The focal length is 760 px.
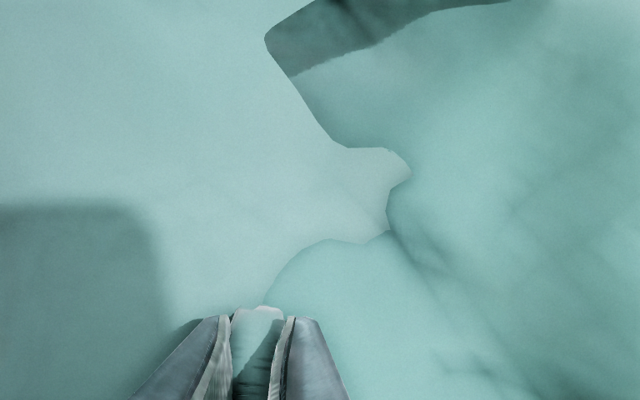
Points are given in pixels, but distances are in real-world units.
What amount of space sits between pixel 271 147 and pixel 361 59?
57mm

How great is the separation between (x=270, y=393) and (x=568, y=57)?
0.084 meters

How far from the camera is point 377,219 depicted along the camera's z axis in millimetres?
139

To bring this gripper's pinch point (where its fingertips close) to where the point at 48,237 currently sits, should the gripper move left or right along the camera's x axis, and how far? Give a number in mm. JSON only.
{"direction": "left", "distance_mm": 39}

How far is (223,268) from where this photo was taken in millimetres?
125

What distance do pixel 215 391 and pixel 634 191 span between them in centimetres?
6.4

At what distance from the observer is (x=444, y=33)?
168 mm

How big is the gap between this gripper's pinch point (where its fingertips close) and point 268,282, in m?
0.018

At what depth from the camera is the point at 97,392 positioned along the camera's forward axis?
0.381 ft

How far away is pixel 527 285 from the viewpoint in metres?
0.117

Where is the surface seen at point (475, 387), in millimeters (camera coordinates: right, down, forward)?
(24, 29, 116)

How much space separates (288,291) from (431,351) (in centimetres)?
2.5

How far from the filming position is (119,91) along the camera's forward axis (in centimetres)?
13.5

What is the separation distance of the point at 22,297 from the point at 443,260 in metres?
0.072

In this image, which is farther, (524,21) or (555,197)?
(524,21)

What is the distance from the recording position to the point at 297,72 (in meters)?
0.194

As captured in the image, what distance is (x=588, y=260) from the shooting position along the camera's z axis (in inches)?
4.27

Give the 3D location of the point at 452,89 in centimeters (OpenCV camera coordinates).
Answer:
(2.6, -2.2, 15.1)

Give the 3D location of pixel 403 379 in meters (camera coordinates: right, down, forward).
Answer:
(0.013, 0.027, 0.114)

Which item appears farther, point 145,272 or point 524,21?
point 524,21

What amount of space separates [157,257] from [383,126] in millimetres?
55

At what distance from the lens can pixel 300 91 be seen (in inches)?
7.38

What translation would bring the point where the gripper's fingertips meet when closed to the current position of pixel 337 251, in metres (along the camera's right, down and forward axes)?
(0.013, -0.014, 0.022)
